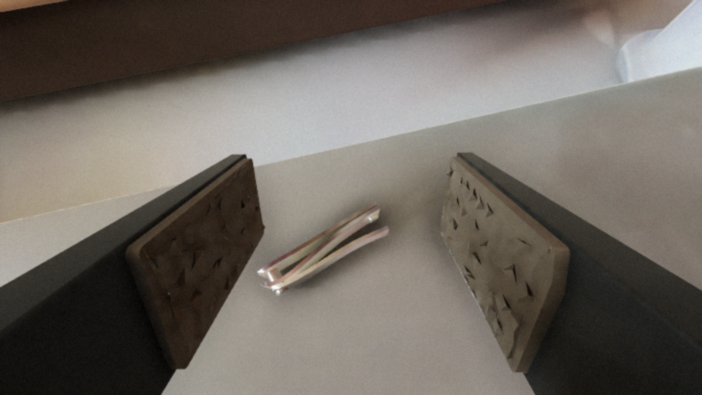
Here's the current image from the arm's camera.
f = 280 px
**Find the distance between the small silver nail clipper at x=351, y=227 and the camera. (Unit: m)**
approximately 0.093 metres

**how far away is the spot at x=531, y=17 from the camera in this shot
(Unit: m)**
approximately 0.802 metres

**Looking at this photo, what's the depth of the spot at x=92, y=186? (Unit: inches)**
approximately 24.7 inches

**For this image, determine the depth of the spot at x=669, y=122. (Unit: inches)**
approximately 4.6 inches

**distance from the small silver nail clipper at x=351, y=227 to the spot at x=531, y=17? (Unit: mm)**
approximately 1021 millimetres

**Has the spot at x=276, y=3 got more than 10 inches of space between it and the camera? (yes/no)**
yes

